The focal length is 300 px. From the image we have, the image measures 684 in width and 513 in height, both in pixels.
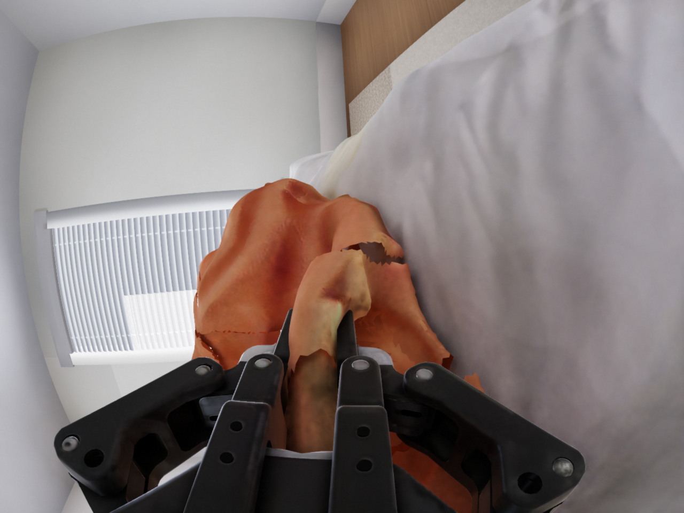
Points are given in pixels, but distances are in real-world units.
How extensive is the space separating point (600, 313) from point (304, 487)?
3.56 inches

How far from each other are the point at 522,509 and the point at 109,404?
10.2 centimetres

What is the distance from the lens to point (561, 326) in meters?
0.082

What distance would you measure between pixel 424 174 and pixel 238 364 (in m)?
0.122

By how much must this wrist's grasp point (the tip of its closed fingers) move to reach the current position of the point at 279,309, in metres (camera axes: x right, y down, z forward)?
(-0.037, 0.007, 0.086)

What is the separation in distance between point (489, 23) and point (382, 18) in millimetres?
886

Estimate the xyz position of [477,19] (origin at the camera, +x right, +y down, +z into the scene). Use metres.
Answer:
(0.480, -0.840, 0.762)

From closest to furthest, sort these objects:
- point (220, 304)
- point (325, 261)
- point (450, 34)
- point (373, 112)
point (325, 261), point (220, 304), point (450, 34), point (373, 112)

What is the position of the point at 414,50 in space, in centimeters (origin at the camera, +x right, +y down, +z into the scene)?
(33.6, -94.8, 113.9)

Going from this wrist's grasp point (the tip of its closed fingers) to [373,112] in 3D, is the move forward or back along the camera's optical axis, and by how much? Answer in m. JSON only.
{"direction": "forward", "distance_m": 1.469}

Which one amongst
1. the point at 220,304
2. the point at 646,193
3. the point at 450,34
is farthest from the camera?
the point at 450,34

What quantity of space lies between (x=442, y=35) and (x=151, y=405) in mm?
1372

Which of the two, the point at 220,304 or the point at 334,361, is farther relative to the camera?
the point at 220,304

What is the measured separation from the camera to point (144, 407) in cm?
6.1

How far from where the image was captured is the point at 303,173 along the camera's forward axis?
0.471m

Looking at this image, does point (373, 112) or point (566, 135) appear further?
point (373, 112)

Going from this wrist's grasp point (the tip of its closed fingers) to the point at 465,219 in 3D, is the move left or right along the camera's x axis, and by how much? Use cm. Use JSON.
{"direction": "right", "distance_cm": 6.3}

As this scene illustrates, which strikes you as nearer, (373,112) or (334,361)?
(334,361)

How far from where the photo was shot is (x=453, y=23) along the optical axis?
87.5 centimetres

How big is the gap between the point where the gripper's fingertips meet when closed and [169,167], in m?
1.975

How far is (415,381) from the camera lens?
78mm

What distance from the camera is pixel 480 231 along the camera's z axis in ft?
0.381

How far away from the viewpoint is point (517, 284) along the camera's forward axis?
0.101 meters

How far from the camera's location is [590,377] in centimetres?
6.5

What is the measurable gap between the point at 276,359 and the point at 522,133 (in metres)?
0.114

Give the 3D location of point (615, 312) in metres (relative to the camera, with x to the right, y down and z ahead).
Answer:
(0.077, 0.016, 0.059)

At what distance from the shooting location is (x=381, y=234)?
6.46 inches
